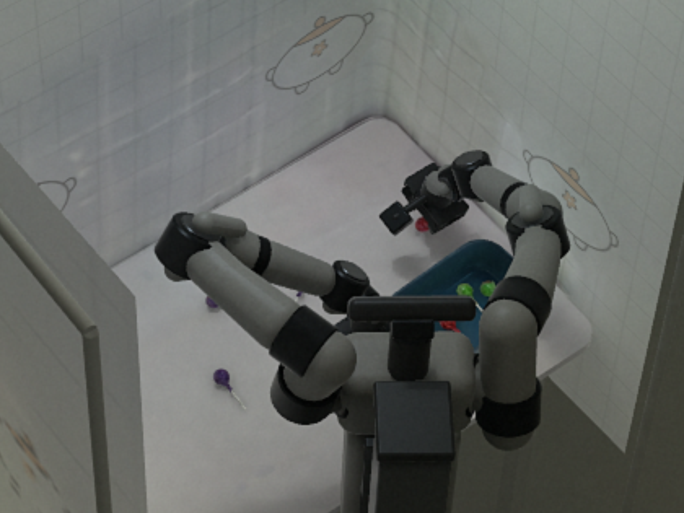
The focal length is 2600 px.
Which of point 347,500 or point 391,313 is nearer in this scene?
point 391,313

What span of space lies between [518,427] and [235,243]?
0.491m

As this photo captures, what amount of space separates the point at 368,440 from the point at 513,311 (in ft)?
1.000

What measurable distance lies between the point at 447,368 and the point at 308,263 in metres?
0.274

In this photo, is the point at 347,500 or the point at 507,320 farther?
the point at 347,500

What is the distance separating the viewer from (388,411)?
363.5 centimetres

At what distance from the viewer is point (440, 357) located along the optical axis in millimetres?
3759

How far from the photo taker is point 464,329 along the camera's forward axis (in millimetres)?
4322

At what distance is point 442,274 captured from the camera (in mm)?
4352

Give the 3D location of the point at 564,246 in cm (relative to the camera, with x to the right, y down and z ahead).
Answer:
(33.5, -1.5, 391.8)

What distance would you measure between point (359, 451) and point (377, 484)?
0.178 meters

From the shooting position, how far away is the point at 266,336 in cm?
365.8

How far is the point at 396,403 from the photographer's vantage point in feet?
11.953

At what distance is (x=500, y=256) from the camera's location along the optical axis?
436.1cm

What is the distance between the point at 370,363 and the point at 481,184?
0.487 m

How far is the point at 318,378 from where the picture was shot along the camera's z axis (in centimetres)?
364.8

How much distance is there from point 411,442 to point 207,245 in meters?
0.409

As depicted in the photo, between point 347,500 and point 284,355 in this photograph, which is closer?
point 284,355

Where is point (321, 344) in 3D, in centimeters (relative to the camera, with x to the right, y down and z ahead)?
(-2.8, 12.3, 363.9)

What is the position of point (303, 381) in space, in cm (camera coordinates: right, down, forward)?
(-5.4, 17.7, 367.5)

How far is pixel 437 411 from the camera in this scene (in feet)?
11.933
